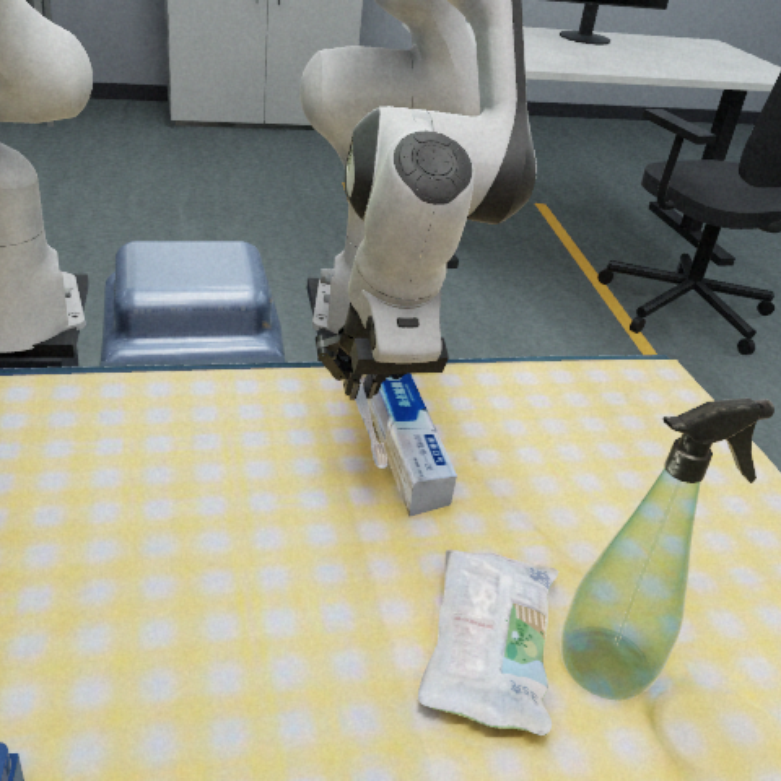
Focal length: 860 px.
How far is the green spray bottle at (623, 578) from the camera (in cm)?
69.8
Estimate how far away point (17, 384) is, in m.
1.066
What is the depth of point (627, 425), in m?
1.138
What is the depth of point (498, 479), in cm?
101.4
